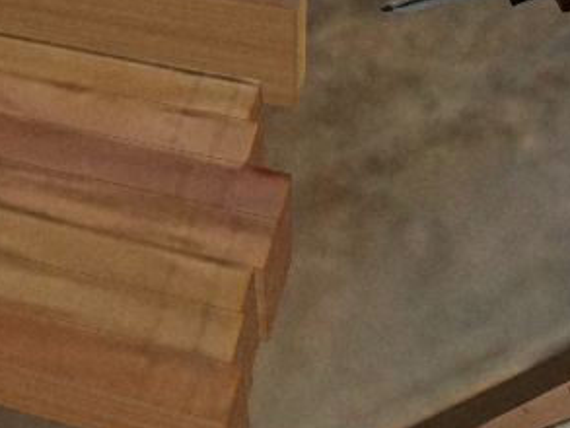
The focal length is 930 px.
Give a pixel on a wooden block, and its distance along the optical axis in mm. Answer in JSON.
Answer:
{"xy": [201, 238], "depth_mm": 359}

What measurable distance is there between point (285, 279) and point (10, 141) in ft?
0.459

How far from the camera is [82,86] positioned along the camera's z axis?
0.392 meters

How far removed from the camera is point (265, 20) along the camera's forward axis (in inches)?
16.63

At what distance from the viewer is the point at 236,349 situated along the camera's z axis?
34.2cm

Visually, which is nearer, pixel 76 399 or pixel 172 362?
pixel 172 362

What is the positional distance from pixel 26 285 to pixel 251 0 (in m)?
0.162

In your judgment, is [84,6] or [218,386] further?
[84,6]

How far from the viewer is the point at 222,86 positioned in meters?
0.392

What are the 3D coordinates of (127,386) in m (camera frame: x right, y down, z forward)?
(-0.056, 0.062, 0.332)

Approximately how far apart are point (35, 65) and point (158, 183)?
8.4 centimetres

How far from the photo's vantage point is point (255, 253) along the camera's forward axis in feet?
1.168

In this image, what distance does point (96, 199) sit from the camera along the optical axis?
0.367 m

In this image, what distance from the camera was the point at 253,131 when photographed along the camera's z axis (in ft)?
1.251

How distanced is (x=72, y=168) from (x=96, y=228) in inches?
1.19

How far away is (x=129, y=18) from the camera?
445mm

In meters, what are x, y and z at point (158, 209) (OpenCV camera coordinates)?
(-0.050, -0.002, 0.365)
